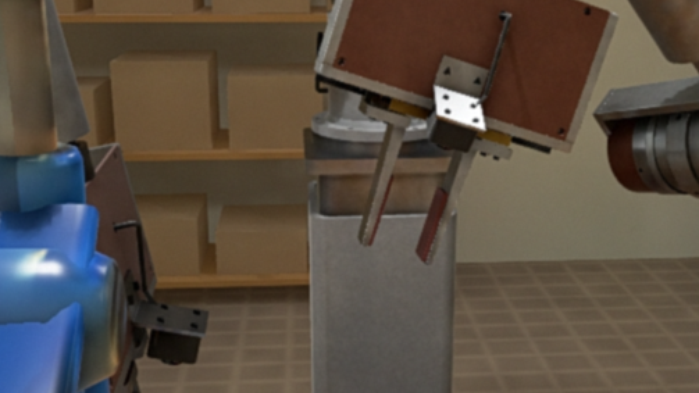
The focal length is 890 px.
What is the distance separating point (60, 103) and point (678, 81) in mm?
472

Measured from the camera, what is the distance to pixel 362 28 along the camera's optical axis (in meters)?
0.481

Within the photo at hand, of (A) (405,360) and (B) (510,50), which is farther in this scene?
(A) (405,360)

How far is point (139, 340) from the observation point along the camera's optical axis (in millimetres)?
452

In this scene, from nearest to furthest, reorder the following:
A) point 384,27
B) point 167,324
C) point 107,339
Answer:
point 107,339 < point 167,324 < point 384,27

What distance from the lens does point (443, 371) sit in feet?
2.923

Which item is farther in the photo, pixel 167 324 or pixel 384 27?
pixel 384 27

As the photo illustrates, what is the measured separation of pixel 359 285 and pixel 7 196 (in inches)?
24.53

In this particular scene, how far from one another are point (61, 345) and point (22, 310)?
14 millimetres

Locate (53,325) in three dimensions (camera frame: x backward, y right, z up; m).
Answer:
(-0.233, -0.077, -0.033)

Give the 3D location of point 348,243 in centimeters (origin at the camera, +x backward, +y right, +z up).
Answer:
(-84.7, -0.1, -4.5)

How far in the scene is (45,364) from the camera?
0.226 meters

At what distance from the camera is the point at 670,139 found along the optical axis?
26.08 inches

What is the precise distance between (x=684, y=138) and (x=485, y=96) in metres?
0.238

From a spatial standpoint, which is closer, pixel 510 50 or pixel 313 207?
pixel 510 50

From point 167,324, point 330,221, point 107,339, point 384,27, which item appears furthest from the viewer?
point 330,221

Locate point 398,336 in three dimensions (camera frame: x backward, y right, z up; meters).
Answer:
(-0.877, 0.048, -0.138)

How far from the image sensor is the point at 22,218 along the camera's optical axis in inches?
9.88

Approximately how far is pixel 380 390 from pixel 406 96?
18.61 inches

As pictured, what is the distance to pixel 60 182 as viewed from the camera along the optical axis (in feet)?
0.836

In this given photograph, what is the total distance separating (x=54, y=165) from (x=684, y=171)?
525mm

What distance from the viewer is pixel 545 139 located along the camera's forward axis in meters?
0.503

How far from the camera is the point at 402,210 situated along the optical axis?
850 millimetres
